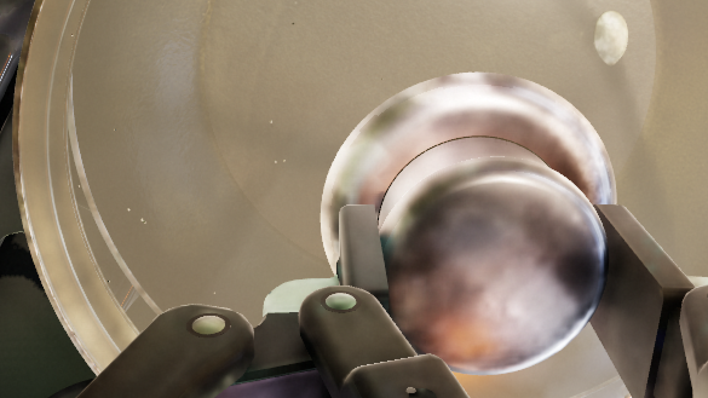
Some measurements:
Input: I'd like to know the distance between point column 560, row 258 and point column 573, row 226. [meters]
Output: About 0.006 m.
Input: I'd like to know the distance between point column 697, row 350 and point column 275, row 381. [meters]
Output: About 0.056 m.
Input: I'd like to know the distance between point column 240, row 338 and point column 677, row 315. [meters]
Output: About 0.066 m.
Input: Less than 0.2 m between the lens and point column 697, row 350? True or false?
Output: True.
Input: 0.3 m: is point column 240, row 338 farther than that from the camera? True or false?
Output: False.
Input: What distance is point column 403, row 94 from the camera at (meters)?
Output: About 0.170 m.
